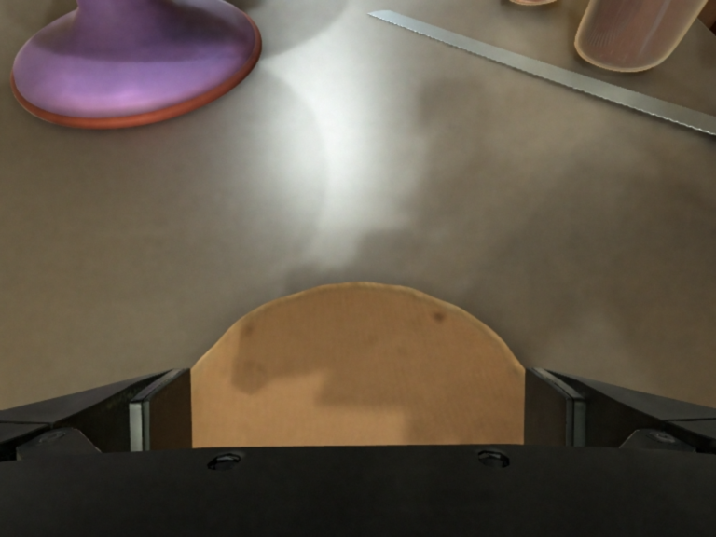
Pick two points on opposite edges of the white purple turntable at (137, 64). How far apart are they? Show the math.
Actual size ≈ 19.7 cm
Endpoints: (14, 64), (256, 64)
Size in the image = 256 - 14 = 242 px
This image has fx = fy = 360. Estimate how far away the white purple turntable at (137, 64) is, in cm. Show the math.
Distance from the camera = focal length · actual size / size in the image = 360 · 19.7 / 242 = 29.3 cm
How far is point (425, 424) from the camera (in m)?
0.137
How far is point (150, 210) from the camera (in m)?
0.232
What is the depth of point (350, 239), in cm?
21.9
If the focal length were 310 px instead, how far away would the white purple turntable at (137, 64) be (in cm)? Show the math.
Distance from the camera = focal length · actual size / size in the image = 310 · 19.7 / 242 = 25.2 cm
